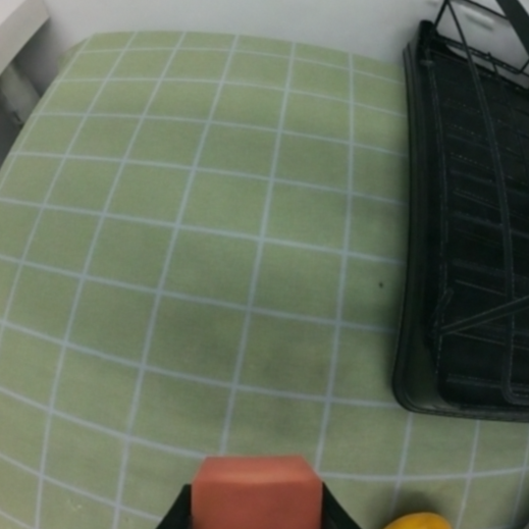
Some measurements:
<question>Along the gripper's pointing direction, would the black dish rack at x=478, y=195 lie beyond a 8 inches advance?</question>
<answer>Nope.</answer>
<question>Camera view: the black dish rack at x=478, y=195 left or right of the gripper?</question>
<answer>right</answer>
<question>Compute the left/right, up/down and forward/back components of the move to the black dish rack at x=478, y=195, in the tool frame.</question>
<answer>Right by 5.8 inches; up by 4.3 inches; forward by 4.1 inches.</answer>
